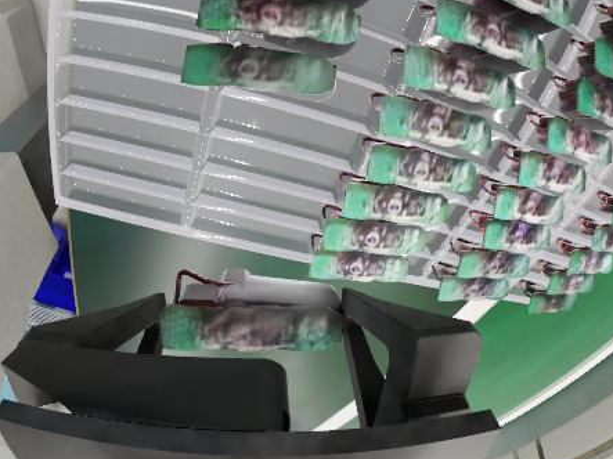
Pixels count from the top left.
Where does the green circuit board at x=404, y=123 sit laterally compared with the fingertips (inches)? 3.1 inches to the right.
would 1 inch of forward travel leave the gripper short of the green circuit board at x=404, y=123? Yes.
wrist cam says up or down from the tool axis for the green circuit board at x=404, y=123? Up.
